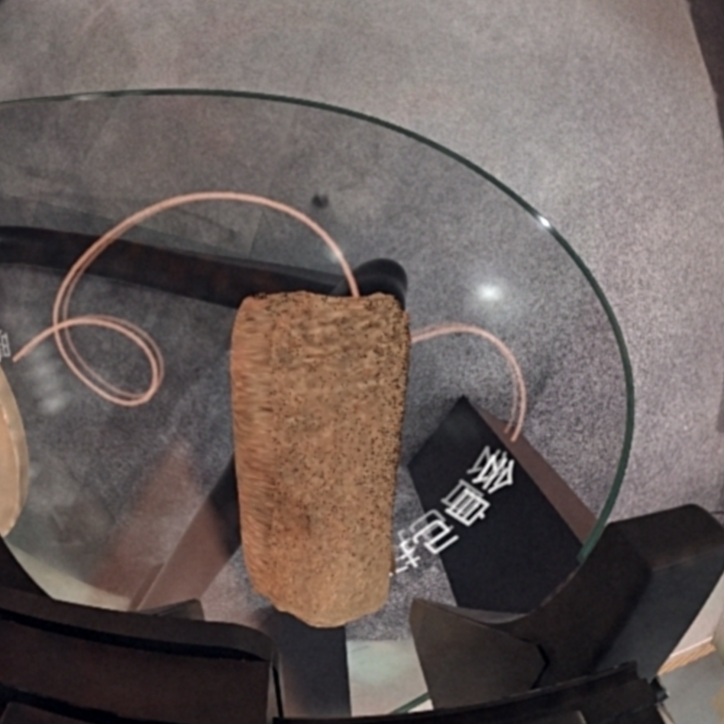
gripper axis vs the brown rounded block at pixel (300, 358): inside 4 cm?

No

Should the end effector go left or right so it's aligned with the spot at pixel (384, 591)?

right

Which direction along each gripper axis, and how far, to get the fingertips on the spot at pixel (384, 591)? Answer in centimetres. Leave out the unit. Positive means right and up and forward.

4.2, -6.5, 6.7

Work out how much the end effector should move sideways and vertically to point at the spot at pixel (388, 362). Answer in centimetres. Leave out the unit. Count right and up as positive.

3.5, 6.6

